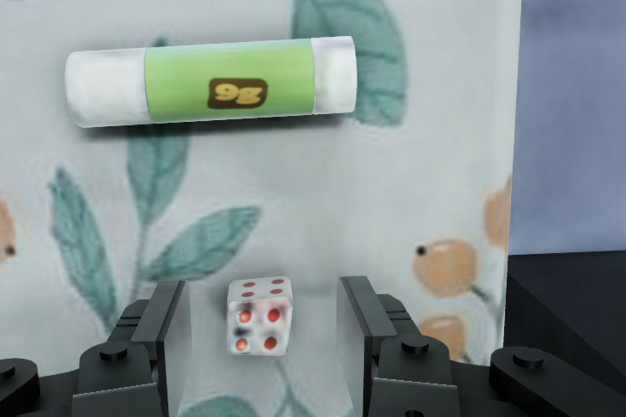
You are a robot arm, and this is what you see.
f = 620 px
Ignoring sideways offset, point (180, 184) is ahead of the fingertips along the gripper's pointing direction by 21 millimetres.
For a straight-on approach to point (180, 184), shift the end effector 22 millimetres to the left and 31 millimetres up.
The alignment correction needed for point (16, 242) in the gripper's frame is 67 millimetres to the left and 15 millimetres up.
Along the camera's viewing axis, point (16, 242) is 169 millimetres out.
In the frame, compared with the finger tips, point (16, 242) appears higher.
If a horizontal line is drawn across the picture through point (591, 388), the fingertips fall above it.
